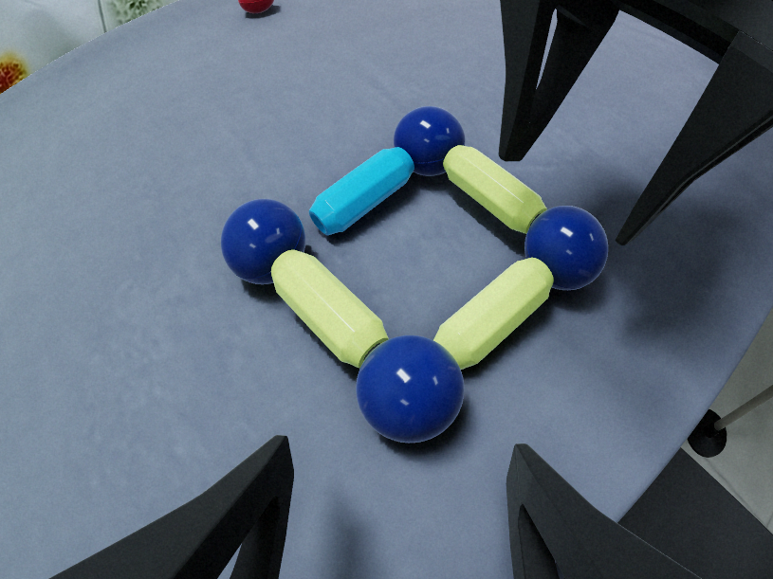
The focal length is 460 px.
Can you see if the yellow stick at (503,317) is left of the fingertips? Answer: No.
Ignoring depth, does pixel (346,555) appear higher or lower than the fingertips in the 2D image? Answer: Lower.
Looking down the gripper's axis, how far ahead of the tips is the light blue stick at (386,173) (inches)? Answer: 4.8 in.
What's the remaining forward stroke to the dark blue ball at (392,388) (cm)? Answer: 2.6 cm.
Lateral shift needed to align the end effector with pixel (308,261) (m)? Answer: Left by 0.035 m.
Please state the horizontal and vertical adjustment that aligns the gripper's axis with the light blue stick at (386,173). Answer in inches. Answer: Left by 0.4 in and up by 1.8 in.
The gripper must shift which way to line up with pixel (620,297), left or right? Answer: Right.
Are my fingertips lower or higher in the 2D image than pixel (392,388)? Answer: Lower.
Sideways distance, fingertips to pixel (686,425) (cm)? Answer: Right by 11.1 cm.
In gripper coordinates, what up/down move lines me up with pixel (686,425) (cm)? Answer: Down by 3.1 cm.
